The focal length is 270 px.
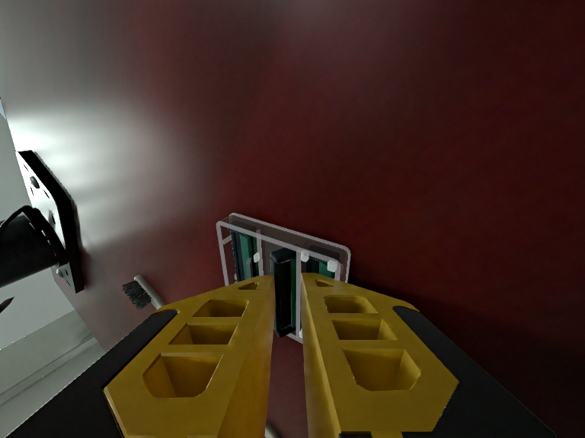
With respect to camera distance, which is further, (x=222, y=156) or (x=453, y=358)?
(x=222, y=156)

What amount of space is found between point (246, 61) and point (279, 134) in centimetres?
2.4

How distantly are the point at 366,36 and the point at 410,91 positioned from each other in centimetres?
1.6

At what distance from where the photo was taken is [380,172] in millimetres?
72

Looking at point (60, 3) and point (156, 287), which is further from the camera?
point (156, 287)

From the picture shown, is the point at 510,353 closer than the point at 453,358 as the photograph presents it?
No

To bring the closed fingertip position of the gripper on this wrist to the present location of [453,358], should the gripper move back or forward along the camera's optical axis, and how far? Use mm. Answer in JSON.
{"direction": "back", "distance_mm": 50}

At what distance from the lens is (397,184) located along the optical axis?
7.0 cm

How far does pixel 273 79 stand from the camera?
80 millimetres

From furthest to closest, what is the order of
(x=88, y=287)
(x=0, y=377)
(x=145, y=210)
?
(x=0, y=377) → (x=88, y=287) → (x=145, y=210)

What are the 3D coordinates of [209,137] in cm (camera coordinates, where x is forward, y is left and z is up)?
(10.5, 3.2, 3.2)

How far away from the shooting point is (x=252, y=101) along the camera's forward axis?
0.285ft

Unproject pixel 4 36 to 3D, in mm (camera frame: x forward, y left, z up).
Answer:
(186, 197, 126)

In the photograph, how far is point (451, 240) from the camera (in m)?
0.068

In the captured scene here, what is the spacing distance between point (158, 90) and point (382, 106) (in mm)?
94

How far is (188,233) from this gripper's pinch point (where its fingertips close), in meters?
0.075

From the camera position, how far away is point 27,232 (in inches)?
10.62

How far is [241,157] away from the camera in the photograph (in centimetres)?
9.9

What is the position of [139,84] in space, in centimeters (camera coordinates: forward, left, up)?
(11.8, 6.7, 5.9)

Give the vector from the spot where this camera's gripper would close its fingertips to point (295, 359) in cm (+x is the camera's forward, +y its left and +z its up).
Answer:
(3.6, -0.3, -4.3)

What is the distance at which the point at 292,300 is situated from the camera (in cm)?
9.9

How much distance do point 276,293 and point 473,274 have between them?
59 mm

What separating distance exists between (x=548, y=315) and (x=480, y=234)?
2.4cm

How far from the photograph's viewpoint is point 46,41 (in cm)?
15.4

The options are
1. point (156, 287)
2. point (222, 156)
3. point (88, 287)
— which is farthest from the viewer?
point (88, 287)

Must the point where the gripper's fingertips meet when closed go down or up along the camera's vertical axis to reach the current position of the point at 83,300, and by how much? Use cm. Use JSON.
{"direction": "down", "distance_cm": 10.1}

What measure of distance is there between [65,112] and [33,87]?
0.044 m
